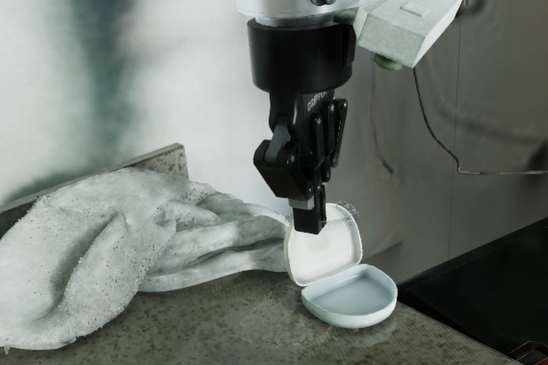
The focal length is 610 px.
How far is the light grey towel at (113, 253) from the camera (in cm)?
55.4
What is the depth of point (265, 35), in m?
0.41
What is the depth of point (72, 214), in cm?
54.9
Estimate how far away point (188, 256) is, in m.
0.59
